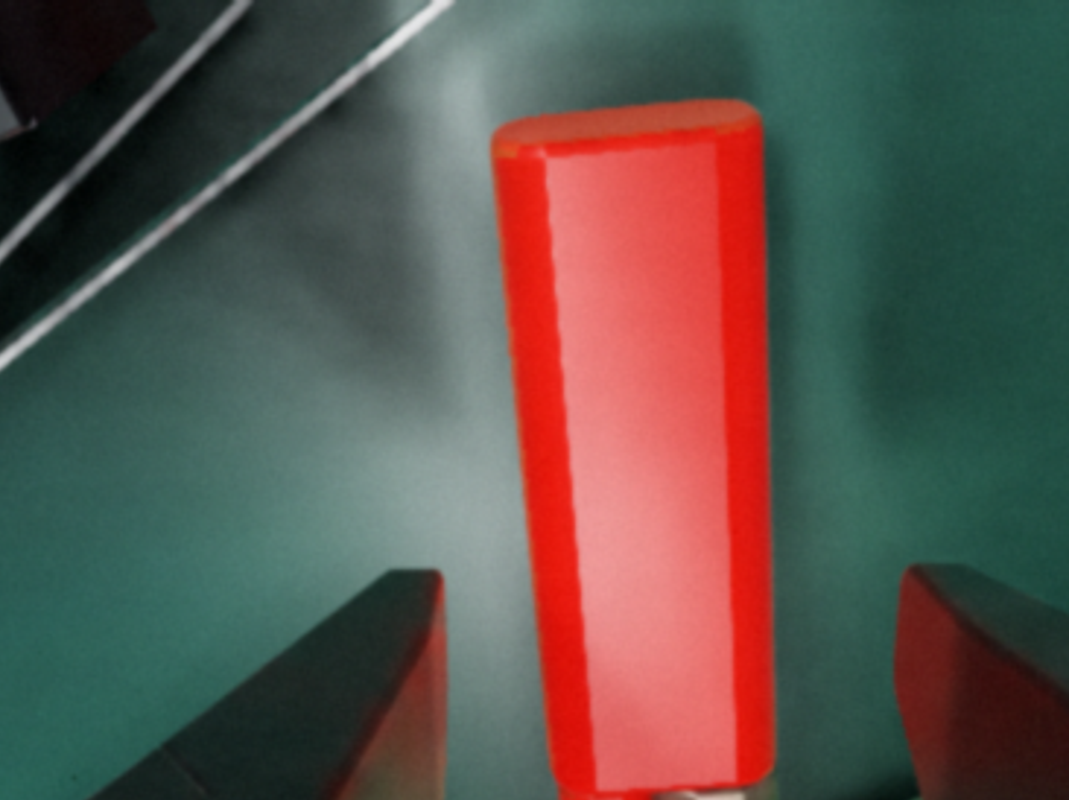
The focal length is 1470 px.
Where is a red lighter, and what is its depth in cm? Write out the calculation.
Pixel: (684, 579)
Opposite edges: (520, 475), (770, 469)
Size in pixels = √((770 - 520)² + (475 - 469)²) = 250 px
Real size ≈ 2.0 cm
Depth = focal length × real size / size in pixels = 1470 × 2.0 / 250 = 11.8 cm
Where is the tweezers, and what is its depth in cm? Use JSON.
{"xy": [132, 255], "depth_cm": 11.2}
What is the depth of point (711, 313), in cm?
11.1
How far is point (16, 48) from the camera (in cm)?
6.1
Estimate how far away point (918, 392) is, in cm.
12.6
